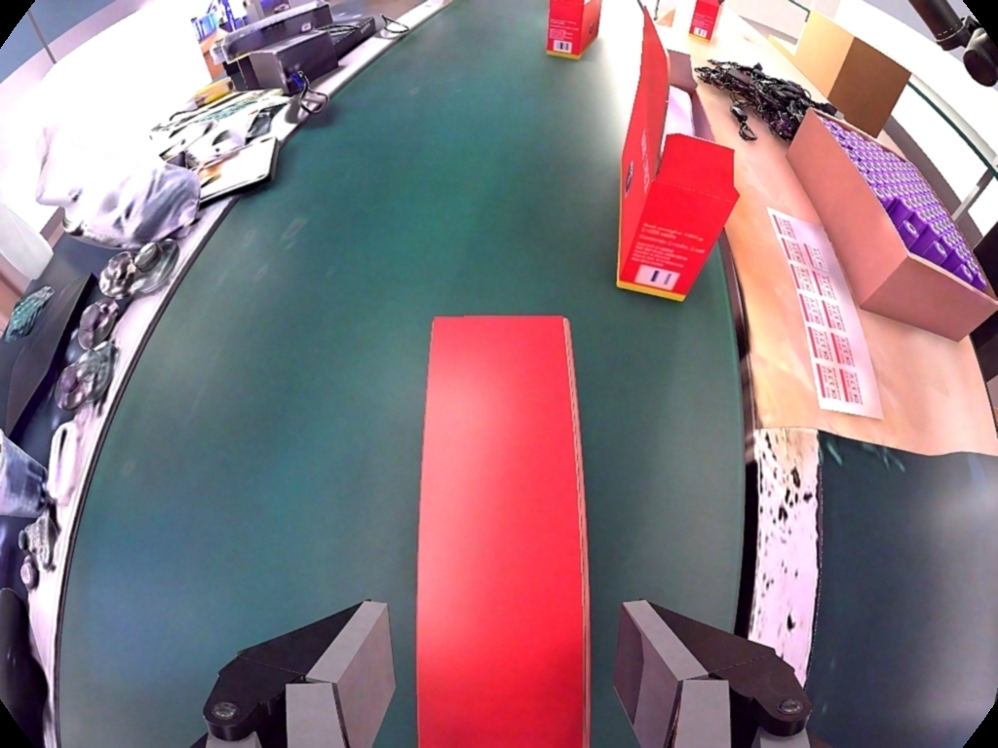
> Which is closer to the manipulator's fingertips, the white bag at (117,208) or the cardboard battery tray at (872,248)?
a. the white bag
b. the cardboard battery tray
b. the cardboard battery tray
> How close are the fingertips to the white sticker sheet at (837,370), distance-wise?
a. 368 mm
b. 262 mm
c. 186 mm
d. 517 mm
b. 262 mm
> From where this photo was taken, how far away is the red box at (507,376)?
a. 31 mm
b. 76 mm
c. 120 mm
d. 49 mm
c. 120 mm
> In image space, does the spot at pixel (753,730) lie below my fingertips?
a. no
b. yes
b. yes
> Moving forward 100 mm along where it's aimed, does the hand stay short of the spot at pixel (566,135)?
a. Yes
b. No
a. Yes
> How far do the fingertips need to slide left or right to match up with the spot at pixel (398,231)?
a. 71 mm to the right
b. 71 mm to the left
b. 71 mm to the left
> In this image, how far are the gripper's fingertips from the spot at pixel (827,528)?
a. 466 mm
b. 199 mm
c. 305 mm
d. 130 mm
b. 199 mm
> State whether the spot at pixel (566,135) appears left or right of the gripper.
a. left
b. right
b. right
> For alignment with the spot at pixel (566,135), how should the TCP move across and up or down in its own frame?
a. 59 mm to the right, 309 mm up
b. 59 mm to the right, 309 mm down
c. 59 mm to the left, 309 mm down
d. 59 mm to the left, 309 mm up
a. 59 mm to the right, 309 mm up
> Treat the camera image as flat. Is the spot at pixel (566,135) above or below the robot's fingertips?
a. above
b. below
a. above
